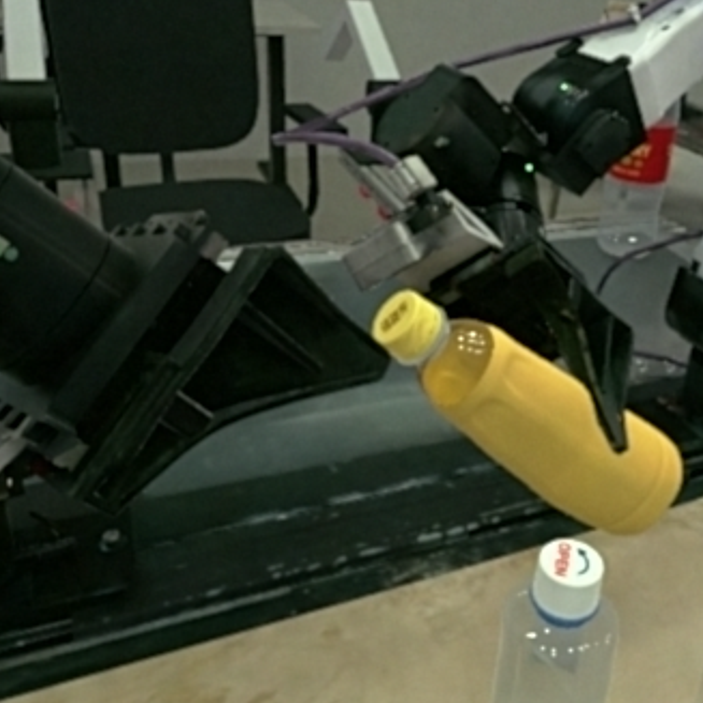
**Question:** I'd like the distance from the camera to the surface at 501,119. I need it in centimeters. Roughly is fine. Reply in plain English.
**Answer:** Roughly 49 cm from the viewpoint.

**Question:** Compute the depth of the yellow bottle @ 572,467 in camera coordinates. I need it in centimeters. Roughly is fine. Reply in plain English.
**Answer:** Maybe 44 cm.

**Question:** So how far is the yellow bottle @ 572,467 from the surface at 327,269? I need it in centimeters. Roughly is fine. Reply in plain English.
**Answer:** roughly 67 cm

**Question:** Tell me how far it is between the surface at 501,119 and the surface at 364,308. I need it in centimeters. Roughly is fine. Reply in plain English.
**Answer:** Estimated: 50 cm.

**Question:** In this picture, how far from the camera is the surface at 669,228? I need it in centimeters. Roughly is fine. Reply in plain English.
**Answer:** Estimated at 125 cm.

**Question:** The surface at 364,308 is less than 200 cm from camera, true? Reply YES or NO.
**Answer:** YES

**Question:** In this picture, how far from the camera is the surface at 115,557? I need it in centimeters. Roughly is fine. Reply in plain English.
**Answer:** The camera is 60 cm from the surface at 115,557.

